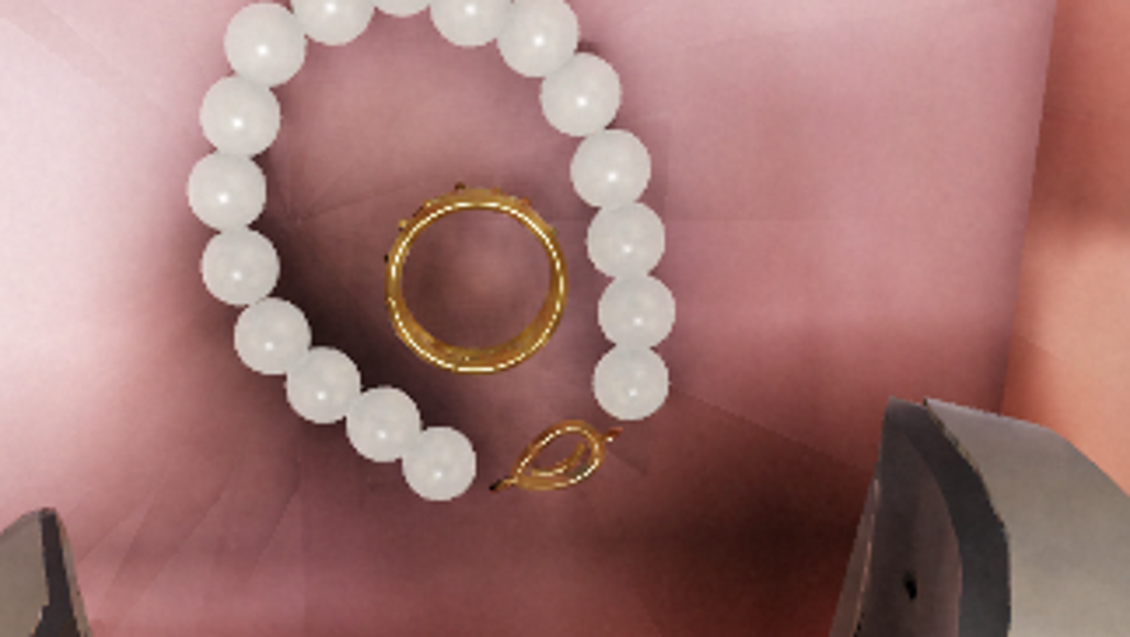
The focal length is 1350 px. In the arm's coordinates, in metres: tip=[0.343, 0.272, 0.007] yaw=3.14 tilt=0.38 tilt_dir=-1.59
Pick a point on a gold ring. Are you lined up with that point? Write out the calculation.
Gold ring: at (449, 358)
Going straight down, the gripper lands at: (445, 369)
Gap right in the image ~ 0.001 m
Gap up in the image ~ 0.005 m
Image right, in the arm's axes = (cos(yaw), sin(yaw)) = (cos(3.14), sin(3.14)) = (-1.000, 0.002)
Image up, in the arm's axes = (-sin(yaw), cos(yaw)) = (-0.002, -1.000)
Move = gap right * image right + gap up * image up = 0.001 * (-1.000, 0.002) + 0.005 * (-0.002, -1.000) = (-0.001, -0.005) m
Target = tip + move = (0.343, 0.272) + (-0.001, -0.005) = (0.342, 0.267) m
Distance to move = sqrt((-0.001)**2 + (-0.005)**2) = 0.005 m
Lined up (within 0.02 m)? 0.005 < 0.02, so yes
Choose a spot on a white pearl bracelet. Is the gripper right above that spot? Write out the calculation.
White pearl bracelet: at (250, 271)
Going straight down, the gripper lands at: (445, 369)
Gap right in the image ~ -0.024 m
Gap up in the image ~ 0.017 m
Image right, in the arm's axes = (cos(yaw), sin(yaw)) = (cos(3.14), sin(3.14)) = (-1.000, 0.002)
Image up, in the arm's axes = (-sin(yaw), cos(yaw)) = (-0.002, -1.000)
Move = gap right * image right + gap up * image up = -0.024 * (-1.000, 0.002) + 0.017 * (-0.002, -1.000) = (0.024, -0.017) m
Target = tip + move = (0.343, 0.272) + (0.024, -0.017) = (0.367, 0.255) m
Distance to move = sqrt(0.024**2 + (-0.017)**2) = 0.029 m
Lined up (within 0.02 m)? 0.029 >= 0.02, so no
